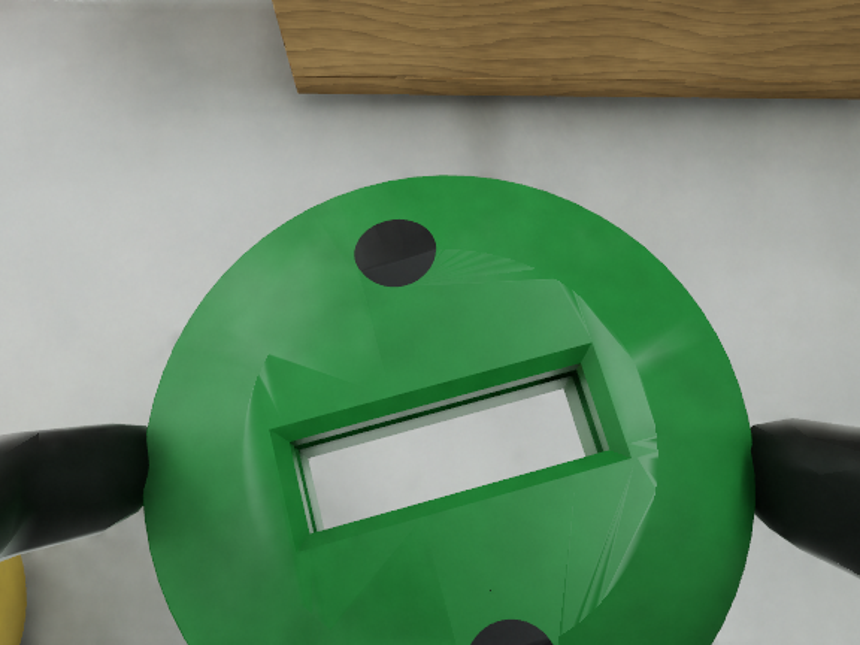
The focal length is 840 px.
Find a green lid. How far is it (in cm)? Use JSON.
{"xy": [394, 269], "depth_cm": 9.0}
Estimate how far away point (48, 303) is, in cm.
19.7
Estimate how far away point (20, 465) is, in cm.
7.5
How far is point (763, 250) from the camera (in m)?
0.202
